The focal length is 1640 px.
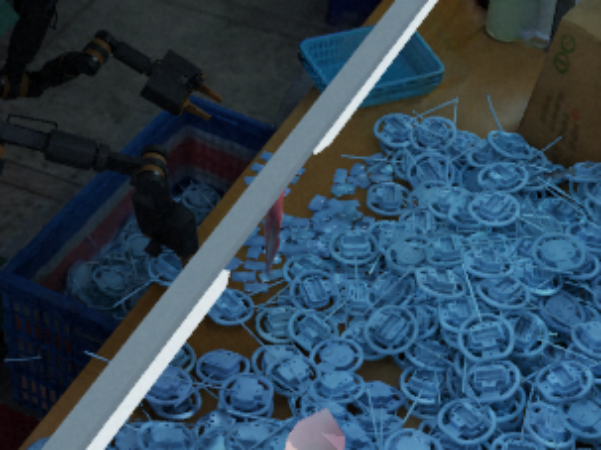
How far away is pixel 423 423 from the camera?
3.021 m

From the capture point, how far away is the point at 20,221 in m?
4.556

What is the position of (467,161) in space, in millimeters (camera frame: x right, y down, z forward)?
(362, -137, 3592)

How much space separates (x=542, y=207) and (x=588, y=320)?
1.027ft

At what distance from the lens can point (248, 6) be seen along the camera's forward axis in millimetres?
5399

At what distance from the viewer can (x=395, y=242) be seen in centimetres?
325.6

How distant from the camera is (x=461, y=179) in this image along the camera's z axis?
351.9 cm

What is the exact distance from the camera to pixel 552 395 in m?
2.981

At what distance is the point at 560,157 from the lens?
140.52 inches

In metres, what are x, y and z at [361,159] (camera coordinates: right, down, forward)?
(0.135, -0.144, 3.624)

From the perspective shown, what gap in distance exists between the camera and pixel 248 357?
3.152 m

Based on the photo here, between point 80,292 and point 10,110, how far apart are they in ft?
3.655

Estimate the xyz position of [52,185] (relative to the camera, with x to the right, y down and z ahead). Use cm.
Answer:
(-71.0, -11.4, 467.8)

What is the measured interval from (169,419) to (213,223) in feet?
1.872

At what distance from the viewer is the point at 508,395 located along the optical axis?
2.931m
